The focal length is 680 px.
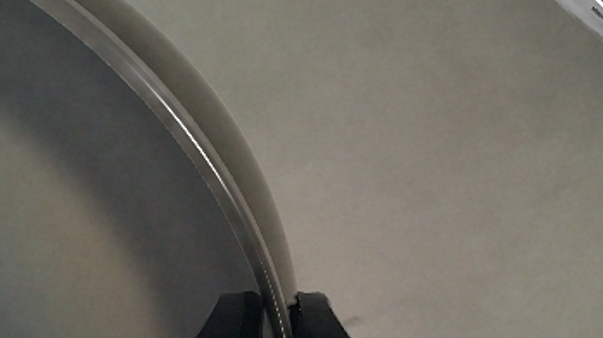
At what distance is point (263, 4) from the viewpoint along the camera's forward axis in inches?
8.69

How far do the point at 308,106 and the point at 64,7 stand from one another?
16.1 cm

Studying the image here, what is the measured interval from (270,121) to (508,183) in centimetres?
8.4

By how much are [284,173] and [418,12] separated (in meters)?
0.072

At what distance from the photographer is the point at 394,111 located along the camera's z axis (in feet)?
0.748

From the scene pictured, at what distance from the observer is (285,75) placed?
0.750ft

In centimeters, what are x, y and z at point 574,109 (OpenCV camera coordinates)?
(8.7, -1.9, 22.0)

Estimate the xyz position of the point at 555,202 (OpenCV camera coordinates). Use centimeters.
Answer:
(8.5, 1.1, 23.2)

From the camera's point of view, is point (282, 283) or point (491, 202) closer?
point (282, 283)

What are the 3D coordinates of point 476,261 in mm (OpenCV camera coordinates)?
(62, 33, 244)

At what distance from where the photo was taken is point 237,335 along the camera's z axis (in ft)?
0.295

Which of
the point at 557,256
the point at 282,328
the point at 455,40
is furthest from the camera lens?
the point at 557,256

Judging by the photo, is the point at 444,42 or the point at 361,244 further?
the point at 361,244

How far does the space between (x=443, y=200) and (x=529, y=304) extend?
51 millimetres

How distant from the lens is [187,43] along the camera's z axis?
0.229 meters

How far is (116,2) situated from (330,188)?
16.1cm

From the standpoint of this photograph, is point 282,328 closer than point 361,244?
Yes

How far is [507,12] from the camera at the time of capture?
0.695 feet

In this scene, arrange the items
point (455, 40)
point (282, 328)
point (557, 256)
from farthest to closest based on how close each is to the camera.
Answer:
point (557, 256) → point (455, 40) → point (282, 328)

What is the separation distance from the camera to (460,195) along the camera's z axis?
0.236 meters

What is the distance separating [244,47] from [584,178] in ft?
0.396

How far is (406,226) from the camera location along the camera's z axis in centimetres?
24.3

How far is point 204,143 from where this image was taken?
0.256 feet
